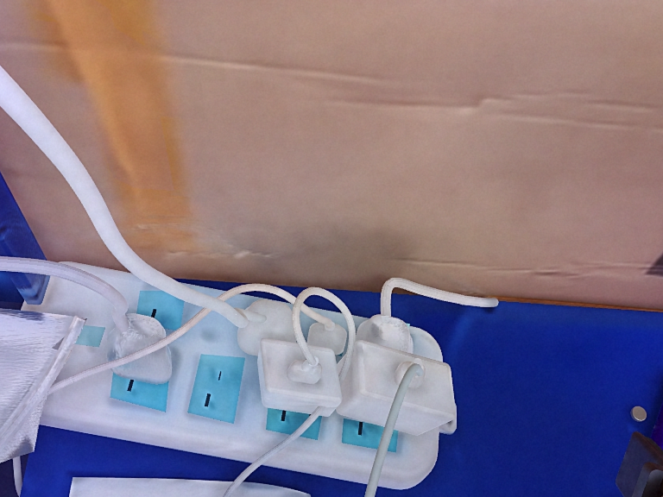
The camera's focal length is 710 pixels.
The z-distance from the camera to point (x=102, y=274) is 425 mm.
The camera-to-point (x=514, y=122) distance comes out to 320 mm.
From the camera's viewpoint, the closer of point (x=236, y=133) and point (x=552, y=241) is point (x=236, y=133).
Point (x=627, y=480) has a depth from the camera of 263 mm.
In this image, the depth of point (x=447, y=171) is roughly 356 mm.
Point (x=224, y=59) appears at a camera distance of 283 mm.
